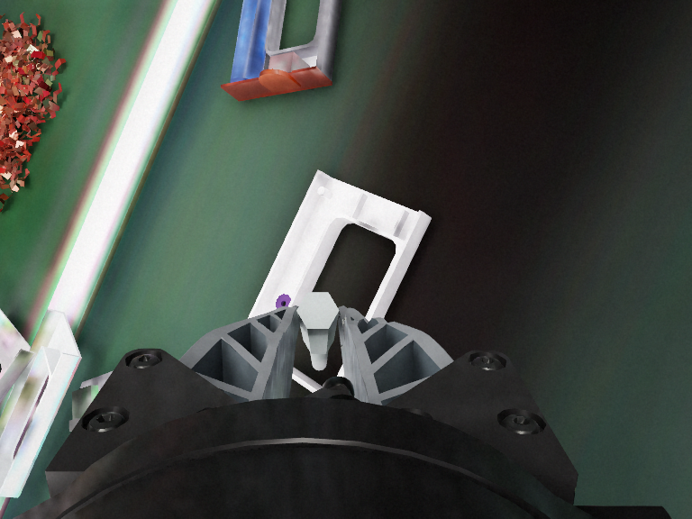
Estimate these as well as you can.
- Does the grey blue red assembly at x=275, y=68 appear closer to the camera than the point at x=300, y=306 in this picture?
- No.
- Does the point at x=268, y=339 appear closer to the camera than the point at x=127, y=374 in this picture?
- No.
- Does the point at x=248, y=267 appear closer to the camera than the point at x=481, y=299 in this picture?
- No.
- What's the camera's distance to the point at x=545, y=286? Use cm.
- 25.1cm.
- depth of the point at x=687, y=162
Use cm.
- 23.4cm.
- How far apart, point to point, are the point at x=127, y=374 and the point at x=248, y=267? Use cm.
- 23.9cm.
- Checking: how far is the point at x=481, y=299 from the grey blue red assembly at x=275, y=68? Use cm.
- 16.6cm.
